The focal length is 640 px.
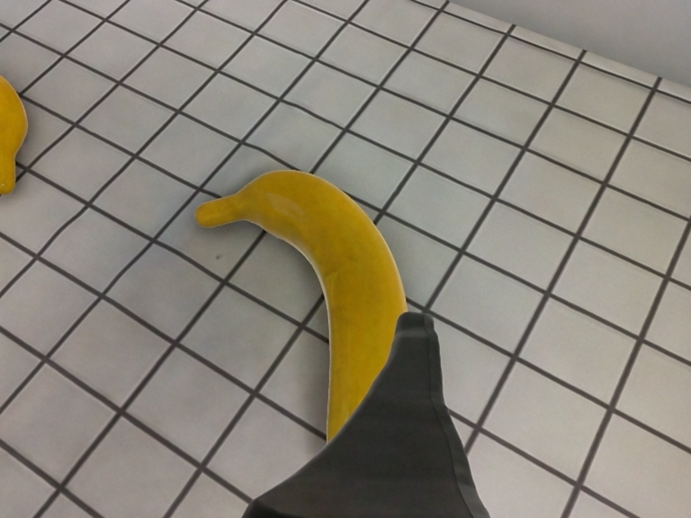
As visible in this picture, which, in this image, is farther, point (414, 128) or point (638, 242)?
point (414, 128)

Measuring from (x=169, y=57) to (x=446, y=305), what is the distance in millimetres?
242

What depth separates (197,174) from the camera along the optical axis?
1.195 ft

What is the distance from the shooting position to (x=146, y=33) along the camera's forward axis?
1.389 ft

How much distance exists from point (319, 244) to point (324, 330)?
0.04 metres

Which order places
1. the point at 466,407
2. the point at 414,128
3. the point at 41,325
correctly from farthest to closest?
1. the point at 414,128
2. the point at 41,325
3. the point at 466,407

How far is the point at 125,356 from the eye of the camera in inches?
12.18

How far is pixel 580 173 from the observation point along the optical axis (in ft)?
1.17

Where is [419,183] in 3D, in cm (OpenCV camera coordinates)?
(4.1, -4.2, 35.7)

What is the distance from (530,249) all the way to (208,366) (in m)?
0.17

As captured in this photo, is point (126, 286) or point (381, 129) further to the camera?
point (381, 129)

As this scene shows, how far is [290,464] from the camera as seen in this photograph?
0.28 m

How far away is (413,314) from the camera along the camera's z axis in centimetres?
11.4

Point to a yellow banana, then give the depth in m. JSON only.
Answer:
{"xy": [332, 246], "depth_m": 0.295}

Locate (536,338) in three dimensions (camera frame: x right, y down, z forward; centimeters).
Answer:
(9.2, 3.8, 30.9)

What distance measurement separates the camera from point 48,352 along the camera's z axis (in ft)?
1.02

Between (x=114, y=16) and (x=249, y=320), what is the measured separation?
25.0 centimetres

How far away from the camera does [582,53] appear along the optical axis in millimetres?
401
